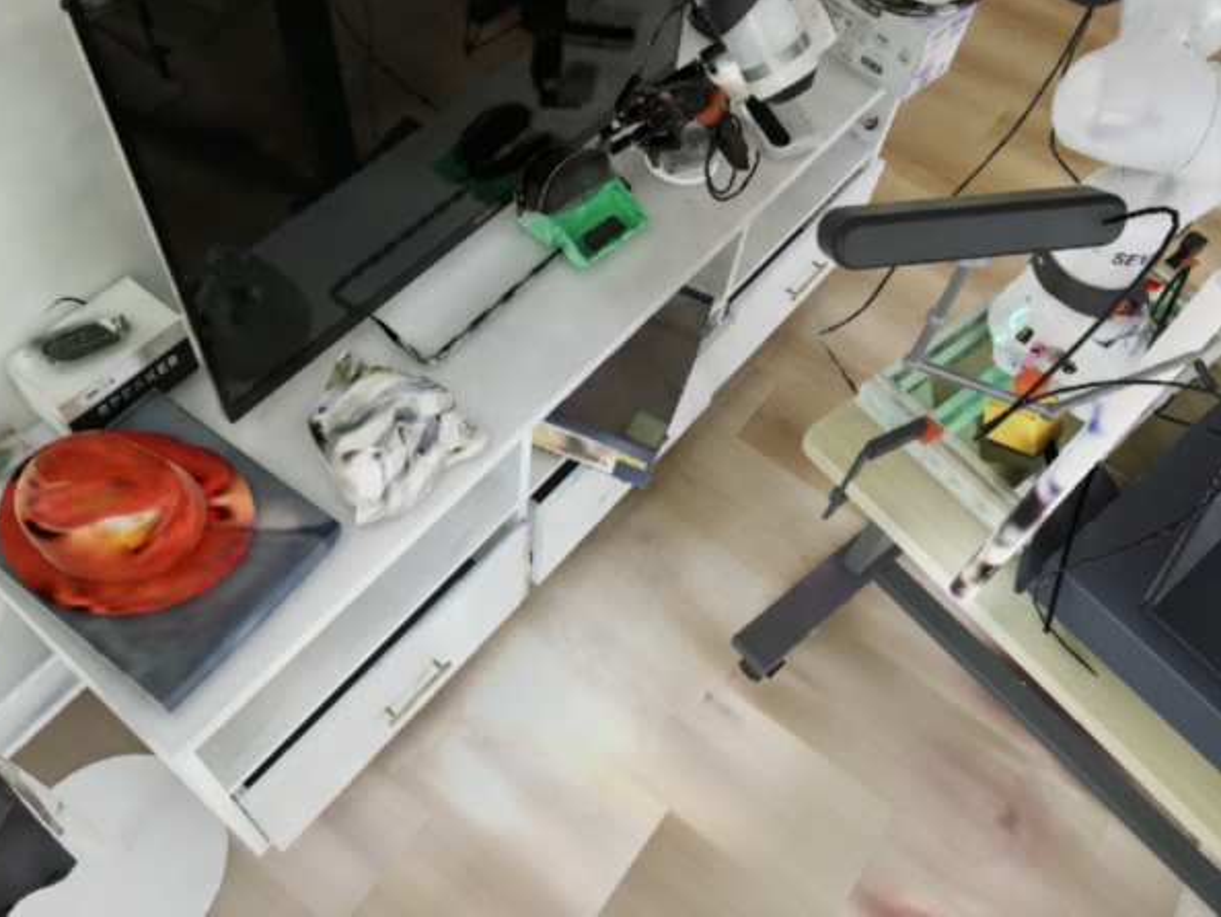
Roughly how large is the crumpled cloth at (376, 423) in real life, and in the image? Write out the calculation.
Actual size ≈ 18.9 cm
Edges: (333, 369), (430, 489)
Size in pixels = √((430 - 333)² + (489 - 369)²) = 154 px
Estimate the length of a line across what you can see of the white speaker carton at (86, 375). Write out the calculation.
Actual size ≈ 20.8 cm
Edges: (35, 411), (176, 313)
Size in pixels = √((176 - 35)² + (411 - 313)²) = 172 px
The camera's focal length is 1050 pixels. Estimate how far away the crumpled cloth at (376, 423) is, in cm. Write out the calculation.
Distance from the camera = focal length × actual size / size in pixels = 1050 × 18.9 / 154 = 128.9 cm
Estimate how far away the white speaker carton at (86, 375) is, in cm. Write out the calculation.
Distance from the camera = focal length × actual size / size in pixels = 1050 × 20.8 / 172 = 127.0 cm
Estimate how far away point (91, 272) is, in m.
1.28
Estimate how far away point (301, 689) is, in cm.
137.2
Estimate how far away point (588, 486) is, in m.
1.68
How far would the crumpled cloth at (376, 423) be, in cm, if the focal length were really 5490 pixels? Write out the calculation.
Distance from the camera = focal length × actual size / size in pixels = 5490 × 18.9 / 154 = 673.8 cm
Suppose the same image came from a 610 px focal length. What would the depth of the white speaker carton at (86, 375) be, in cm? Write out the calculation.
Distance from the camera = focal length × actual size / size in pixels = 610 × 20.8 / 172 = 73.8 cm
